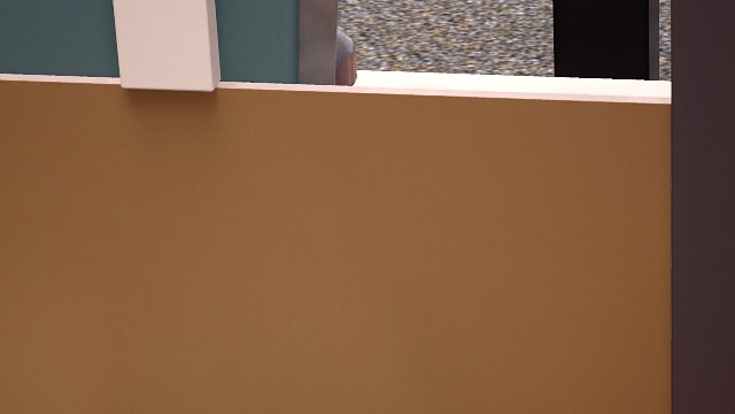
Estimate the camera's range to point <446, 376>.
20.2 inches
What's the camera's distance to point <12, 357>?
21.0 inches
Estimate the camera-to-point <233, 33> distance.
19.5 inches
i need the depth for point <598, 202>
19.3 inches
